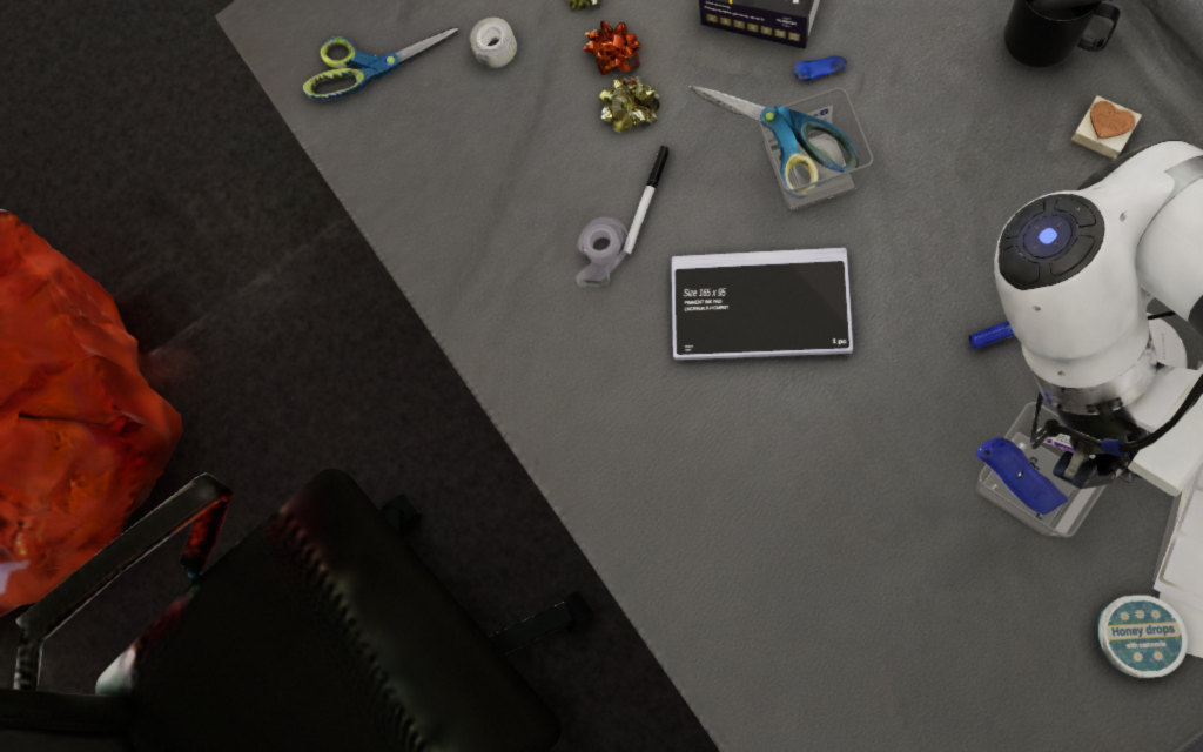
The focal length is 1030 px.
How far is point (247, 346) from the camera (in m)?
2.043
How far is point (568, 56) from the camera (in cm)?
127.4
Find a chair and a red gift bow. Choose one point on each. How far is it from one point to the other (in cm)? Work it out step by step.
Chair: pixel (301, 672), depth ≈ 137.9 cm
Red gift bow: pixel (615, 39), depth ≈ 123.5 cm
Difference in the image plane ≈ 90.0 cm
Depth difference = 137.9 - 123.5 = 14.4 cm
Distance = √(difference in the image plane² + depth difference²) = √(90.0² + 14.4²) = 91.1 cm
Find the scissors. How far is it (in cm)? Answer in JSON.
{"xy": [790, 125], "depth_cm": 112.0}
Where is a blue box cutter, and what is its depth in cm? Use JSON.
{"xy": [1042, 492], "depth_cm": 102.0}
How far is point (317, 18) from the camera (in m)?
1.346
